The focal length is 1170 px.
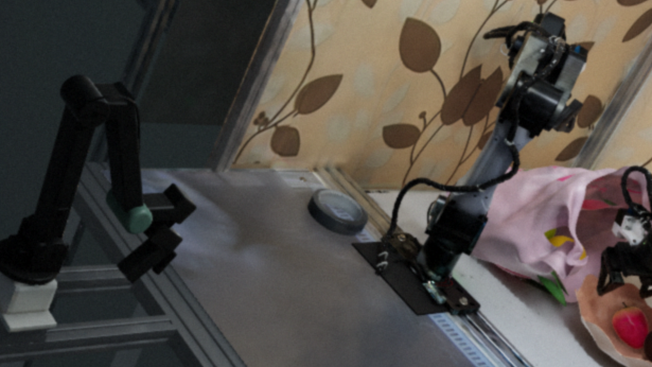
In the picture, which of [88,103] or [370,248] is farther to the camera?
[370,248]

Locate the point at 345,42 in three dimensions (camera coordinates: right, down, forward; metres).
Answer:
(0.032, -0.238, 1.984)

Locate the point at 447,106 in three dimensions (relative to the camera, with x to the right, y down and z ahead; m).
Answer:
(0.233, -0.148, 2.257)

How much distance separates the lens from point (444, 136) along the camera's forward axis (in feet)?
7.584

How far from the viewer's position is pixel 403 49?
2079 millimetres

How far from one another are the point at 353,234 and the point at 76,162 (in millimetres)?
753

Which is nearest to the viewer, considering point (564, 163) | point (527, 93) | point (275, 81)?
point (527, 93)

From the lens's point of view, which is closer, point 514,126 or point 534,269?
point 514,126

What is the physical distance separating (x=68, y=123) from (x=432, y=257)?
806mm

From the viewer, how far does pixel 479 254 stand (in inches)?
82.29

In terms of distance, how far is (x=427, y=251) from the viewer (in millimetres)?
1932

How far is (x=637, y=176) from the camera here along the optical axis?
6.723 ft

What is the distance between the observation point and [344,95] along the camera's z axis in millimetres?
2064

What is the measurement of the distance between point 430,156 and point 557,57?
653 millimetres

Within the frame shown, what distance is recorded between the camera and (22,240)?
1367 millimetres

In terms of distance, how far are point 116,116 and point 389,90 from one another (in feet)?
2.974

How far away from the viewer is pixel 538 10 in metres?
2.236
